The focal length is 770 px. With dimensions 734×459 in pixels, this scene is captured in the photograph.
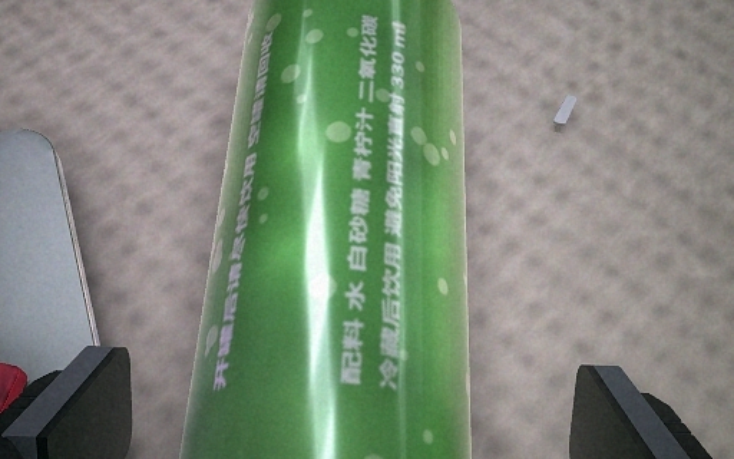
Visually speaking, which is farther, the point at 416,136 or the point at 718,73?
the point at 718,73

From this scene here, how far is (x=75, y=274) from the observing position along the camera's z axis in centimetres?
18.4

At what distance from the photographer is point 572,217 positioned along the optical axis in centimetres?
21.2

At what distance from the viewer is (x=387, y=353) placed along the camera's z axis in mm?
132

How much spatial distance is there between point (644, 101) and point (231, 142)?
0.433 ft

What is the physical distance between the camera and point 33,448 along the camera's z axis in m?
0.109

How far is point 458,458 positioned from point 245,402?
0.039 meters

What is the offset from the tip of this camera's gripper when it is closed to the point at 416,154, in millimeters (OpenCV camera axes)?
(13, -47, 2)

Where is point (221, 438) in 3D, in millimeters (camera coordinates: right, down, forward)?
(-24, 35, 129)

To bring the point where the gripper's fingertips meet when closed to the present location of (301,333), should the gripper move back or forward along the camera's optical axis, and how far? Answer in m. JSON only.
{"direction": "back", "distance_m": 0.021}

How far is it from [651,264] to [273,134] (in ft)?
0.366

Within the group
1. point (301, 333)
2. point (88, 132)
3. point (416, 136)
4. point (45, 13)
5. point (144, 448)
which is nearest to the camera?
point (301, 333)

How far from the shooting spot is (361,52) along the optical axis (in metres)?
0.163

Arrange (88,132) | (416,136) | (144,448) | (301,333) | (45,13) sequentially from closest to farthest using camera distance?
(301,333), (416,136), (144,448), (88,132), (45,13)

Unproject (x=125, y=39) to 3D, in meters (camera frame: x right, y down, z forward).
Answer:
(-0.075, -0.059, 0.238)

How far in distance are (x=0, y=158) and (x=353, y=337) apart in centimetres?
12.0

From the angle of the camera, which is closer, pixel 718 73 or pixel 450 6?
pixel 450 6

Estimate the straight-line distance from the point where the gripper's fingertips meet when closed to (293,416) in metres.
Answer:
0.029

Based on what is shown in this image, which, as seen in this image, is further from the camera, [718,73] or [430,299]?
[718,73]

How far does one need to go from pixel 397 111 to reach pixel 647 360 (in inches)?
3.66

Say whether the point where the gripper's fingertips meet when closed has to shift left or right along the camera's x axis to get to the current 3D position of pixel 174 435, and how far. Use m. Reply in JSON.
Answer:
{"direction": "left", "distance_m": 0.042}

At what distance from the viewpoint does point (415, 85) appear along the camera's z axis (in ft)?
0.537

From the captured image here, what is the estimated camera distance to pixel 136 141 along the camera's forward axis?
0.220 meters

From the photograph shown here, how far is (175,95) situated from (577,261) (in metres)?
0.125

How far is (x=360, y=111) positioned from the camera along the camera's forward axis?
0.510 feet

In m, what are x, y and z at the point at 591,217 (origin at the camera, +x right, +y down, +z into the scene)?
(0.062, -0.003, 0.212)

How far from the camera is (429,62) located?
170 mm
